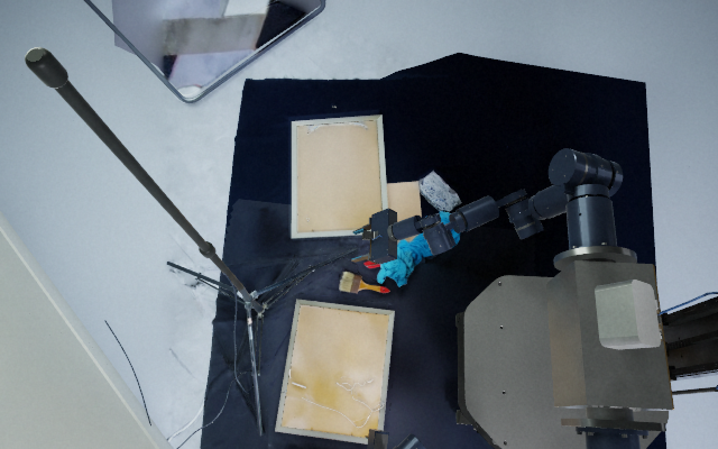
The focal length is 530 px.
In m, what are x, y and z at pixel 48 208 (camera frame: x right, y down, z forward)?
(-1.344, -0.070, 2.295)

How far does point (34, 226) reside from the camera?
2268 millimetres

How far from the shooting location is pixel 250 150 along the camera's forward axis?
2.357m

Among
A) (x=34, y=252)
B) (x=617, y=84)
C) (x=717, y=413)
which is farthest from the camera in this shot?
(x=617, y=84)

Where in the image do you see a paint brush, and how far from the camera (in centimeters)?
(347,285), 210.6 centimeters

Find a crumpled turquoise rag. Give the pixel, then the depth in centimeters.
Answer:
(404, 266), 210.8 centimeters

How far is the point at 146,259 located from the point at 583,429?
1.769 meters

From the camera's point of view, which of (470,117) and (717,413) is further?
(470,117)

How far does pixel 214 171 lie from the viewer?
233.1 cm

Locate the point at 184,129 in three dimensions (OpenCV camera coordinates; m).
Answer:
(-0.792, -0.431, 2.406)

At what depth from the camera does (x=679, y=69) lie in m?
2.427

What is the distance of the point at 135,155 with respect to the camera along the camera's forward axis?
7.778ft

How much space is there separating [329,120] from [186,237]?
800 millimetres

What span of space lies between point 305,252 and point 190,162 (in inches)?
26.70

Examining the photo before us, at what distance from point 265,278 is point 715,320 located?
1537 mm

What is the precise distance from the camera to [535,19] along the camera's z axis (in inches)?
100.41

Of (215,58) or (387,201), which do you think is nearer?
(387,201)

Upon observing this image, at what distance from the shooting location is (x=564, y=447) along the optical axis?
1.534 m

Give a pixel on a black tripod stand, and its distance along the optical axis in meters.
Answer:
[40,65], 0.631 meters

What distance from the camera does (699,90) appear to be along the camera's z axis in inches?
93.91
